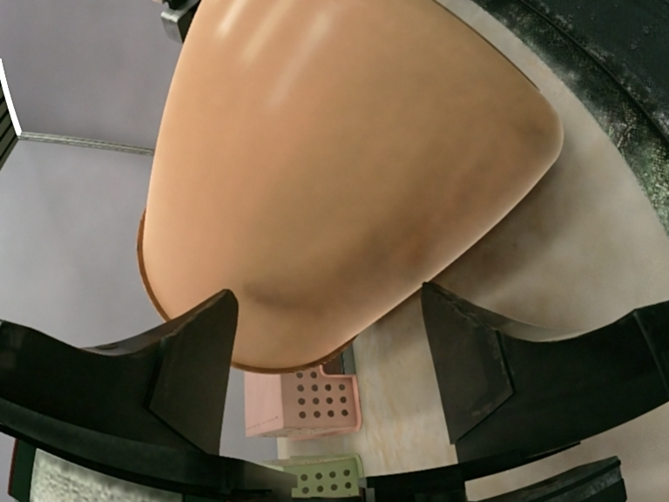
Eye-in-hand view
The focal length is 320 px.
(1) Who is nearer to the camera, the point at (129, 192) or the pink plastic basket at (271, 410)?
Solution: From the camera's viewpoint, the closer of the point at (129, 192) and the pink plastic basket at (271, 410) is the pink plastic basket at (271, 410).
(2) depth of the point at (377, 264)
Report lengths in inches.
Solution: The point at (377, 264) has a depth from the camera of 5.1 in.
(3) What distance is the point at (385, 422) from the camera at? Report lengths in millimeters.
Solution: Measured from the camera, the point at (385, 422) is 276 mm away.
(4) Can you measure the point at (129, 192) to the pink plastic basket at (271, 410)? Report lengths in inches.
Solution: The 3D distance between the point at (129, 192) and the pink plastic basket at (271, 410) comes to 28.7 in.
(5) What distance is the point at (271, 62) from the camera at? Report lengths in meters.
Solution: The estimated depth of the point at (271, 62) from the camera is 0.082 m.
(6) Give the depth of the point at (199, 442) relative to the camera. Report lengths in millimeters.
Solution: In this image, the depth of the point at (199, 442) is roughly 88 mm.
